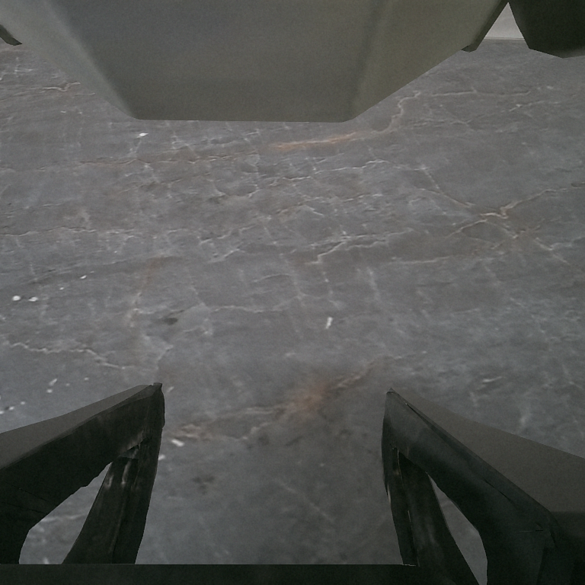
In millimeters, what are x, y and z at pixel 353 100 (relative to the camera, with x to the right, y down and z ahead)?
(4, -13, 35)

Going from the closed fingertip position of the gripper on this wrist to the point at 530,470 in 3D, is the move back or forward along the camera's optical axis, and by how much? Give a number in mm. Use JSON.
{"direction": "back", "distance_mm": 61}

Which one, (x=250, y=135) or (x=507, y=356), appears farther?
(x=250, y=135)

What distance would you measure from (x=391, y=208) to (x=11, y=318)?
0.19 m

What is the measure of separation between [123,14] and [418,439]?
3.20 inches

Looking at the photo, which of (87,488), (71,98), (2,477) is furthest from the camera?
(71,98)

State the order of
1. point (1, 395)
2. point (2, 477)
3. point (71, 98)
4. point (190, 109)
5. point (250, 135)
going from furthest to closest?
1. point (71, 98)
2. point (250, 135)
3. point (1, 395)
4. point (2, 477)
5. point (190, 109)

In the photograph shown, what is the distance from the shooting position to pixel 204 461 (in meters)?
0.17

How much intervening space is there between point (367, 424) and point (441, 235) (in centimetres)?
11.5

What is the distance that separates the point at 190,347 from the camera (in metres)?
0.20

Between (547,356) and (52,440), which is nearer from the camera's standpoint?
(52,440)

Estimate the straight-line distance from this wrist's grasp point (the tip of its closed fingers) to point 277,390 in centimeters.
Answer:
7.2

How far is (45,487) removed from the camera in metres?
0.07

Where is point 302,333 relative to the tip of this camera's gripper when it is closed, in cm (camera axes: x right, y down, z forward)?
(1.0, -1.2, 9.0)

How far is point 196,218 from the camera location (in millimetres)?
257

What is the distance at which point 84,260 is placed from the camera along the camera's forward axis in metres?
0.23

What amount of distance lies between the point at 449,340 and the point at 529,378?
0.111ft

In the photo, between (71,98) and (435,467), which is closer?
(435,467)

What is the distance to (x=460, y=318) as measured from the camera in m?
0.22

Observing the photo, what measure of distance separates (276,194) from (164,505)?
0.17m

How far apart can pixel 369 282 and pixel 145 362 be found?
10.5 centimetres

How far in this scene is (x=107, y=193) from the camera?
267mm

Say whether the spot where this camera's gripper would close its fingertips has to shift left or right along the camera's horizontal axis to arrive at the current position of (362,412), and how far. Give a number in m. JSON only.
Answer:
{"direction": "right", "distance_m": 0.032}

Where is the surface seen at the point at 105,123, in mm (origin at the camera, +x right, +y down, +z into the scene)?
(-117, -106, 312)

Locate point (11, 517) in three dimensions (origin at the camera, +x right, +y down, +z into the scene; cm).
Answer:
(-3.4, 2.7, 6.0)

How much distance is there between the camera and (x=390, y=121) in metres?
0.32

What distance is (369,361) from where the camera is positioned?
0.20m
